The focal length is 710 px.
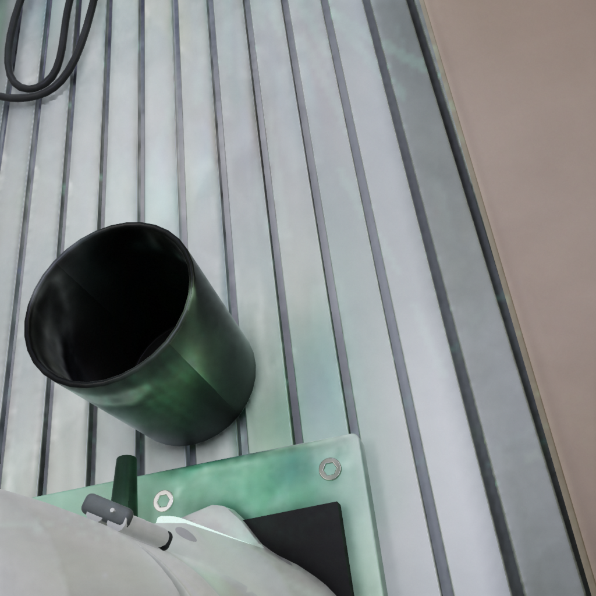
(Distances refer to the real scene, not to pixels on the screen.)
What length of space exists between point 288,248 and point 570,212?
22.9 centimetres

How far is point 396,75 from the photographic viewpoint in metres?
0.488

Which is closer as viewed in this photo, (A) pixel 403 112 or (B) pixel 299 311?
(B) pixel 299 311

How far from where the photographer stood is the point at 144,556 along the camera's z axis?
17.7cm

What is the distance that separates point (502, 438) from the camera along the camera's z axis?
351 mm

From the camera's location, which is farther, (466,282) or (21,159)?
(21,159)

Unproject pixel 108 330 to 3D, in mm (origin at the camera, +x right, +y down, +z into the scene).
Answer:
(-106, 18, 398)

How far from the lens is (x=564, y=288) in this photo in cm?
22.3

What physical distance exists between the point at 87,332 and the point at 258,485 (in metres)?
0.123

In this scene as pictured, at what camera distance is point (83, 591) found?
13.3 centimetres

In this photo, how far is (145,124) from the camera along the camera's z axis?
53.5 cm

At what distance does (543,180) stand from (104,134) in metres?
0.394

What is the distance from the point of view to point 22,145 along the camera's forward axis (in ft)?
1.847

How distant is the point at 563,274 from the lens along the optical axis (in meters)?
0.225

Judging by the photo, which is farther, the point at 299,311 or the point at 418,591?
the point at 299,311

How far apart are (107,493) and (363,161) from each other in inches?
9.98

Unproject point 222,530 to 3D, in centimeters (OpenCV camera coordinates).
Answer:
(-3.7, 11.2, 34.3)
